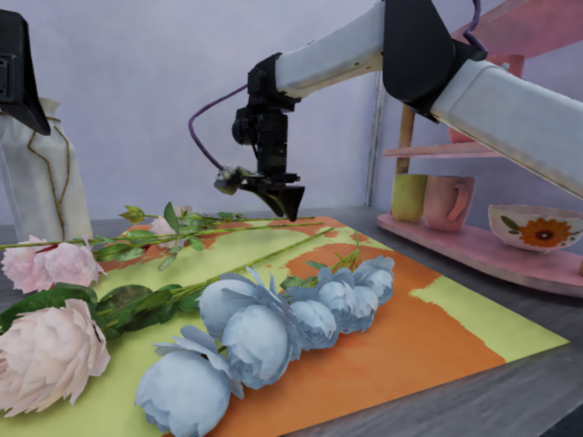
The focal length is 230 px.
From the camera, the pink mug located at (440, 215) is more distant than the pink tiered rack located at (559, 274) by seventeen centimetres.
The camera is separated from the blue flower stem located at (248, 338) by fourteen centimetres.
In this image, the depth of the spot at (463, 420) is roughly fifteen centimetres.
Between the pink rose stem located at (35, 266) and the bowl located at (544, 221), the greater distance from the camera belongs to the bowl.
The distance from the camera to the spot at (428, 406) is fifteen centimetres.
The spot at (544, 131) has a depth from the camera of nineteen centimetres.
The camera's distance to the spot at (411, 315) comes out to twenty-four centimetres.
From the viewpoint of this photo, the spot at (49, 295) is seventeen centimetres away.
